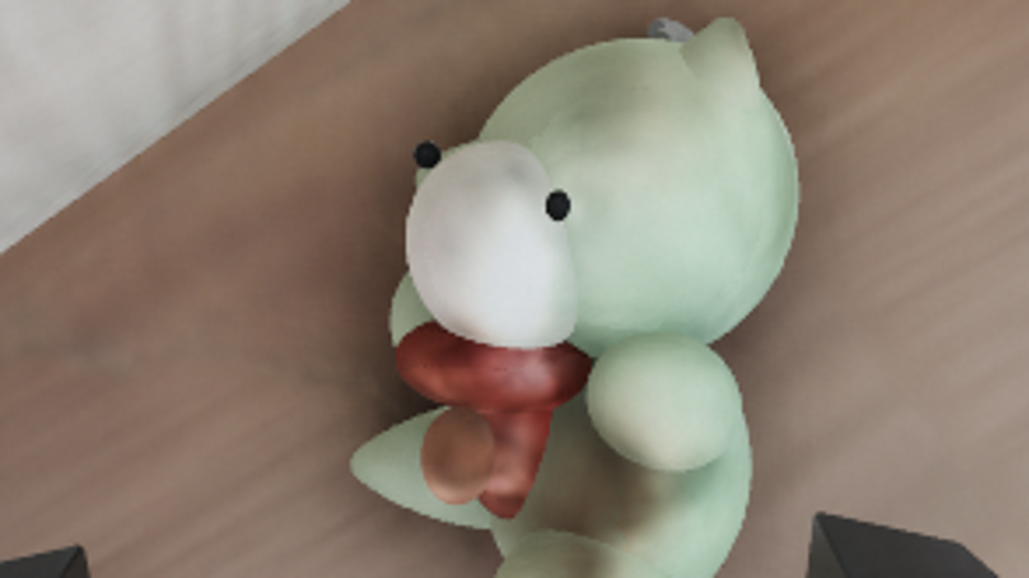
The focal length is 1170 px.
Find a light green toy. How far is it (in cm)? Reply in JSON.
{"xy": [519, 225], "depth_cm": 11.6}
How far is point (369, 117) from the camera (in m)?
0.148
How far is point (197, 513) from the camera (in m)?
0.157
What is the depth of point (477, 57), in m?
0.147
